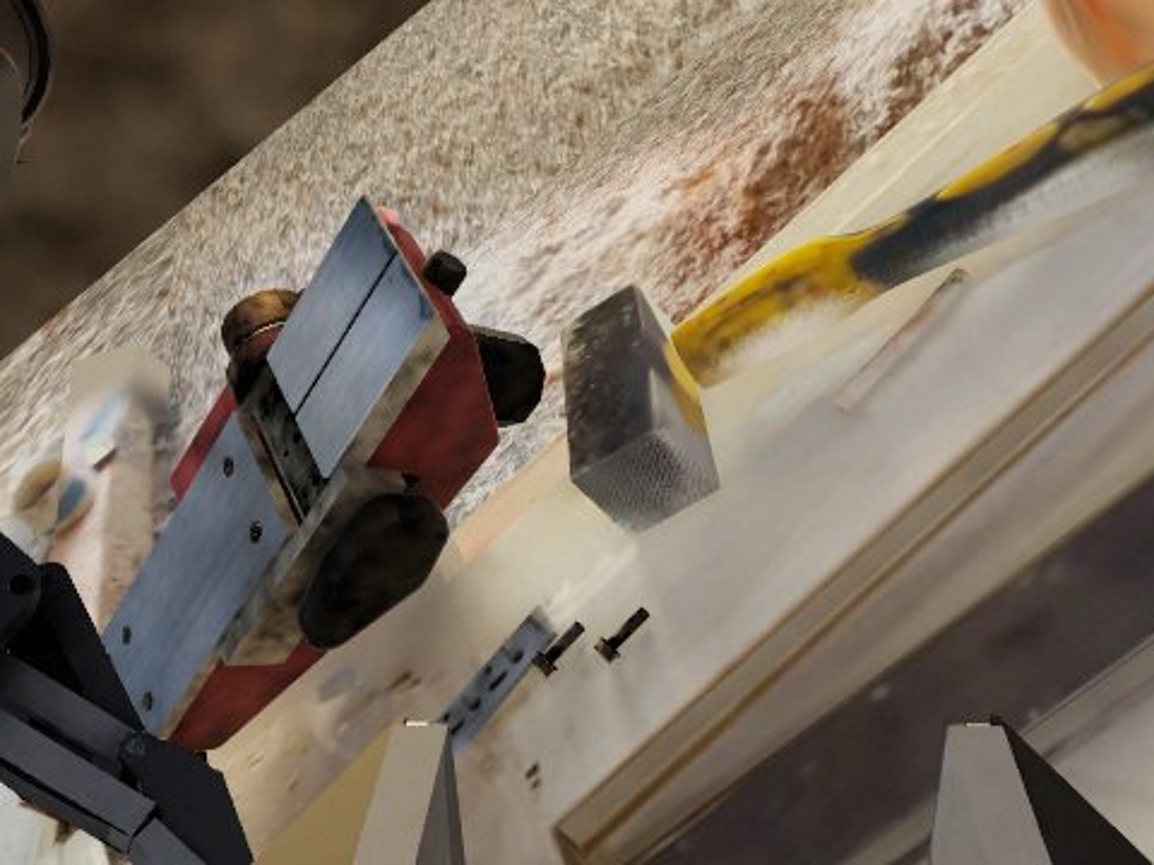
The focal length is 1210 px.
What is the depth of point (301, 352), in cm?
47.7
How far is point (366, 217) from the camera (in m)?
0.46
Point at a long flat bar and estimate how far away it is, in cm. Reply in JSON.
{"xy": [847, 791], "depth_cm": 36.7}
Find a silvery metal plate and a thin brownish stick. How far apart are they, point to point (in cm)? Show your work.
Silvery metal plate: at (515, 664), depth ≈ 48.6 cm
Thin brownish stick: at (960, 275), depth ≈ 47.4 cm
Gap across the image ≈ 23.5 cm
Depth gap = 48.6 − 47.4 = 1.2 cm
Total distance = √(gap across the image² + depth gap²) = √(23.5² + 1.2²) = 23.5 cm
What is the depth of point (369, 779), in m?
0.13
